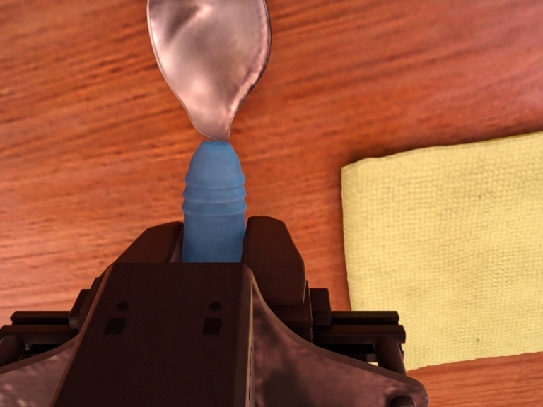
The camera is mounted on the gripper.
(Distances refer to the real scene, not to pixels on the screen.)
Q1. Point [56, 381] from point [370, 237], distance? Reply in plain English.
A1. It comes to 0.130 m.

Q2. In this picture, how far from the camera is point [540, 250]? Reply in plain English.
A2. I'd say 0.218 m.

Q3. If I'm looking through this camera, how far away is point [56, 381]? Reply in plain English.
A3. Roughly 0.118 m.

